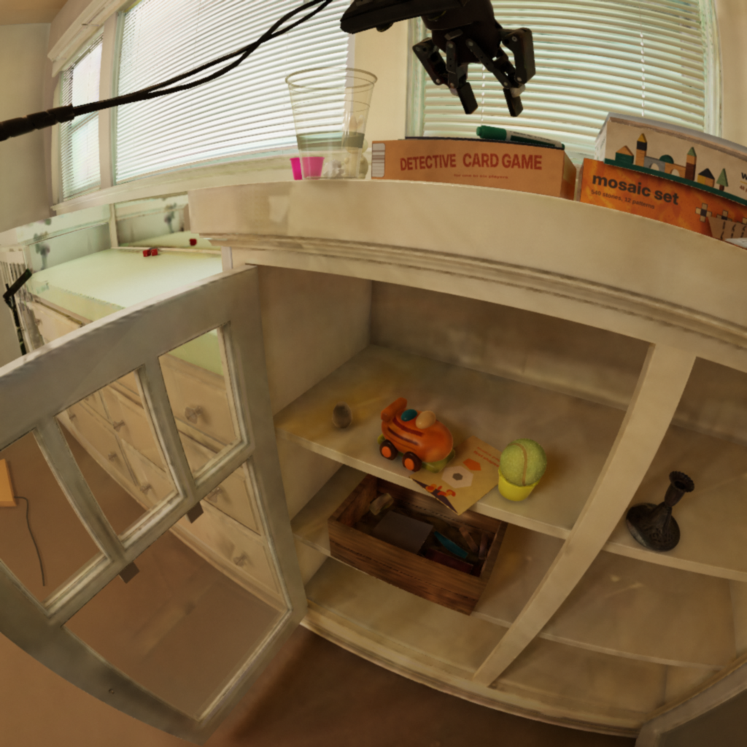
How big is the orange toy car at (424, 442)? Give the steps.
Physical size ≈ 12.1 cm
Edge pixels: (381, 421), (454, 457)
Size in the image = √((454 - 381)² + (457 - 421)²) = 81 px
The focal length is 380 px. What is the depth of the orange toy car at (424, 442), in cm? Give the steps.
Depth = focal length · physical size / size in the image = 380 · 12.1 / 81 = 56.8 cm
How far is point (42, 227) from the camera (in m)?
1.065
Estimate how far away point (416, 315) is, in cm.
83.8
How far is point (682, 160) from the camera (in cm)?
26.9
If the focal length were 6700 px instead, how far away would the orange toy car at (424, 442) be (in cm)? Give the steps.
Depth = focal length · physical size / size in the image = 6700 · 12.1 / 81 = 1000.9 cm
